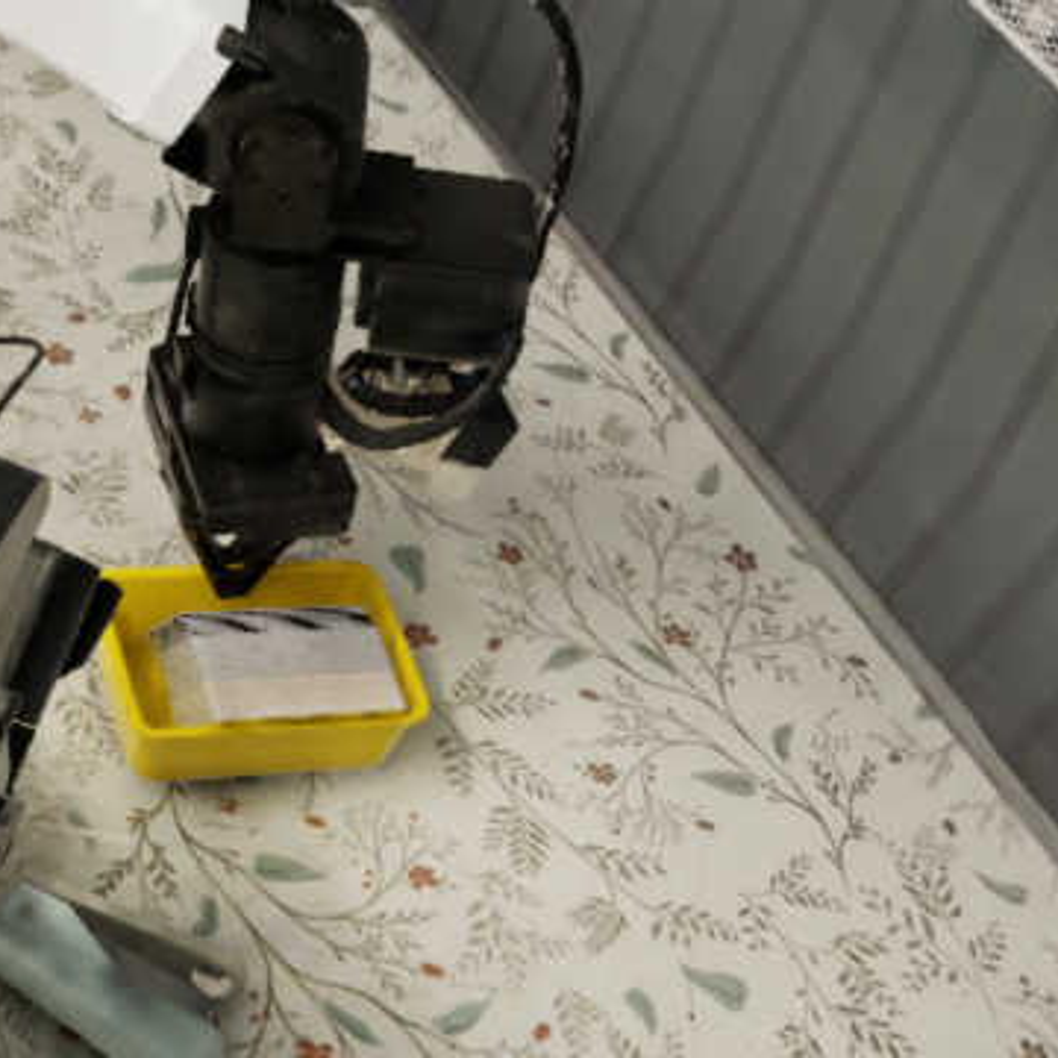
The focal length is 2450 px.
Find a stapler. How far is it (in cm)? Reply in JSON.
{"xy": [83, 985], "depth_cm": 91.9}
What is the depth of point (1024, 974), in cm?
108.7
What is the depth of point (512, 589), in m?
1.180
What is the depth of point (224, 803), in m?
1.034
